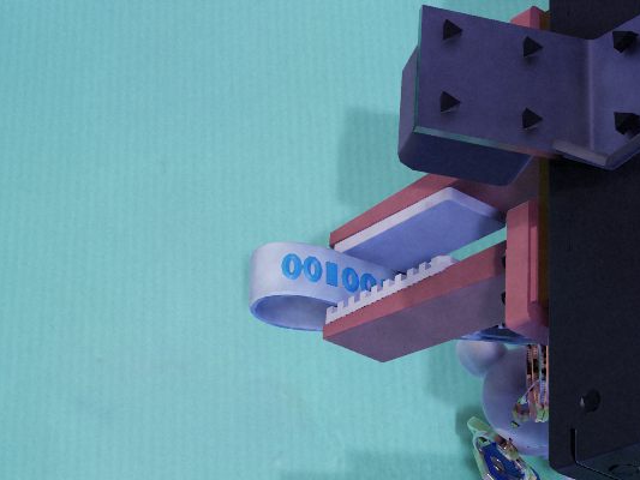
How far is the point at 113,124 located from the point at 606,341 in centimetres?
29.6

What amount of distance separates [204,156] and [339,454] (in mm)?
113

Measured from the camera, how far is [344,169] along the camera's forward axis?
54.2 centimetres

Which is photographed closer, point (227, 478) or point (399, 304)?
point (399, 304)

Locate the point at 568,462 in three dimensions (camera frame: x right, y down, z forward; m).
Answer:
(0.043, 0.039, 0.286)

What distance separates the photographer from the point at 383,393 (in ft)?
1.67

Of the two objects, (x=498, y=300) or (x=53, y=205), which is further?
(x=53, y=205)

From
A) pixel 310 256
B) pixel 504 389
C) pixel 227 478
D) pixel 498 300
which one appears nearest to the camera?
pixel 498 300

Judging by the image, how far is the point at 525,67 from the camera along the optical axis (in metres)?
0.31

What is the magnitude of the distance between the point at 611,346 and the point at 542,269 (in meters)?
0.03

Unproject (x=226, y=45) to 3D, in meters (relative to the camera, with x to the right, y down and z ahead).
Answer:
(-0.032, -0.067, 0.567)

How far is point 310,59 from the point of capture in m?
0.56

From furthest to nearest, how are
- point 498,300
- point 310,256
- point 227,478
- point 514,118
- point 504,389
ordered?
point 227,478 > point 504,389 > point 310,256 > point 498,300 > point 514,118

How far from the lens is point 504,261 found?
1.062ft

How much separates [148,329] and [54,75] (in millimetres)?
105

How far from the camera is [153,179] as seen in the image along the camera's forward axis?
0.54 meters

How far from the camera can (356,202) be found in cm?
53.7

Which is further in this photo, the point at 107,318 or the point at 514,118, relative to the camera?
the point at 107,318

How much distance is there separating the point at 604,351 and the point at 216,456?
0.23 meters

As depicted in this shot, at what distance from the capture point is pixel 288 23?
1.874 feet

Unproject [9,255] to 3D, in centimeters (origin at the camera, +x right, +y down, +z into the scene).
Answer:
(-10.0, 0.5, 52.9)

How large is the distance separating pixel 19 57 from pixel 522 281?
0.978ft

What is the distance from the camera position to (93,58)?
0.57 meters
